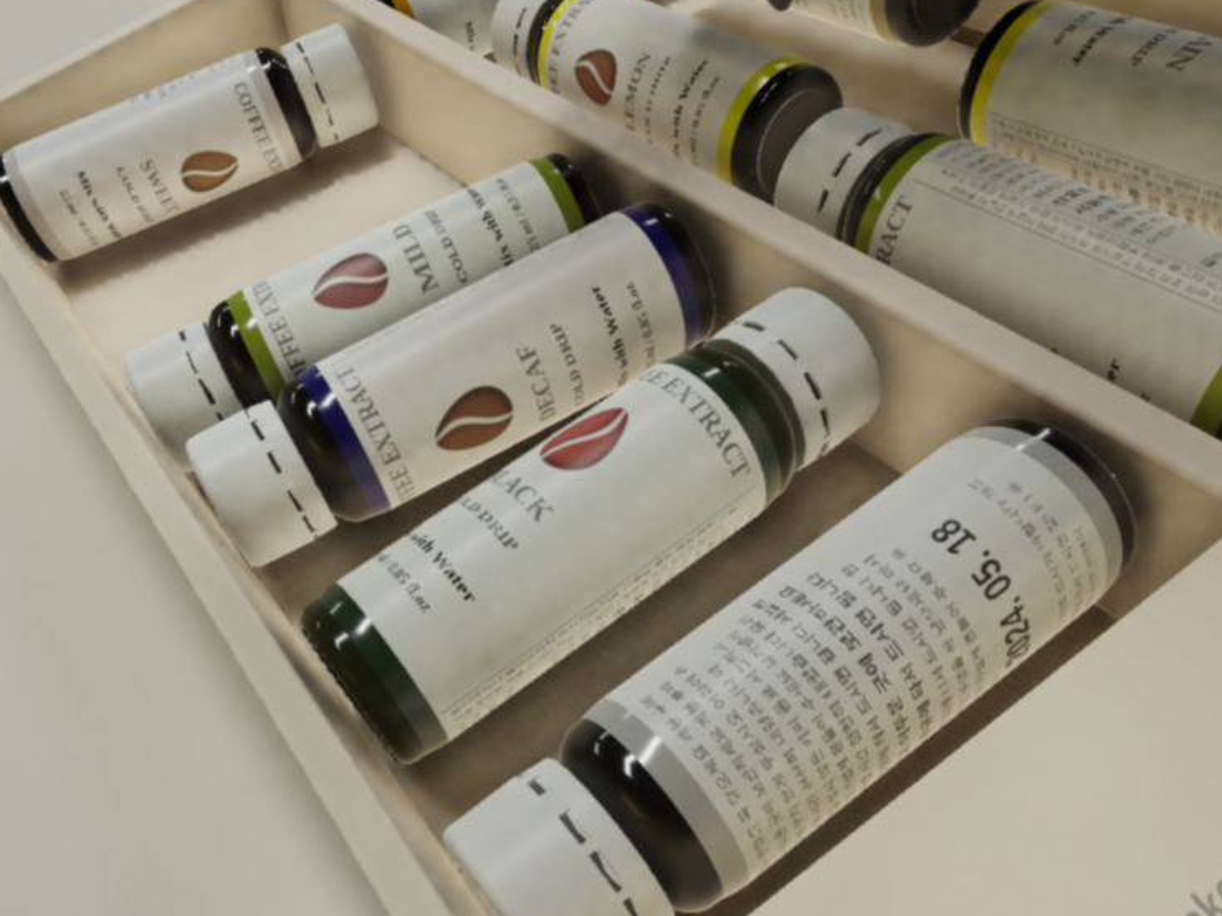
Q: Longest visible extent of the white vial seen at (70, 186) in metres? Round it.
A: Approximately 0.06 metres.
